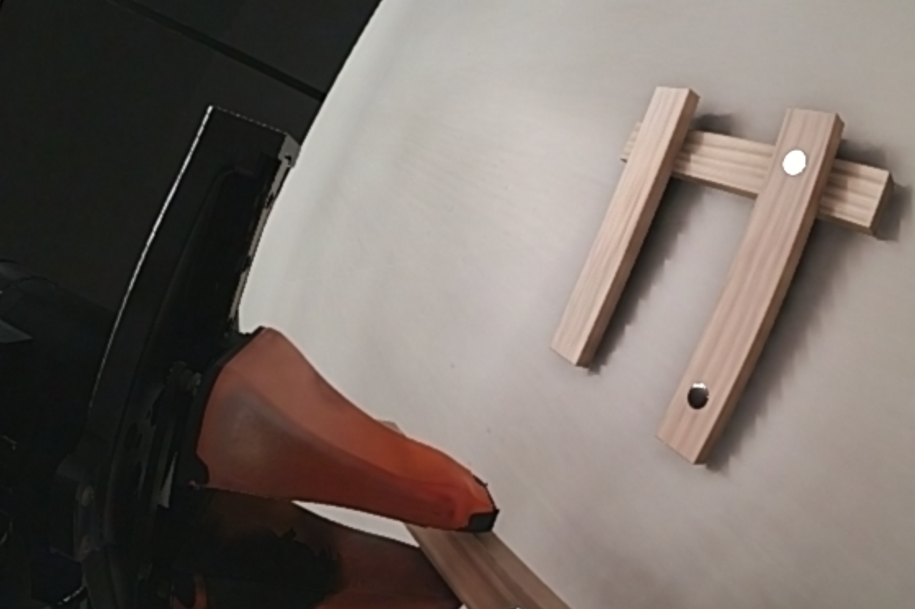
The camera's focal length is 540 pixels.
distance camera the plain pale wooden stick near (678, 110)
I need it in centimetres.
=> 18.1 cm.
The plain pale wooden stick near (678, 110) length, in centimetres?
=> 10.8 cm.
I'd like the distance from the camera to the wooden stick near (727, 364). I need it in centimetres.
=> 14.2 cm.
Distance, the plain pale wooden stick near (678, 110) to the wooden stick near (727, 364), in centimetres?
=> 9.2 cm.
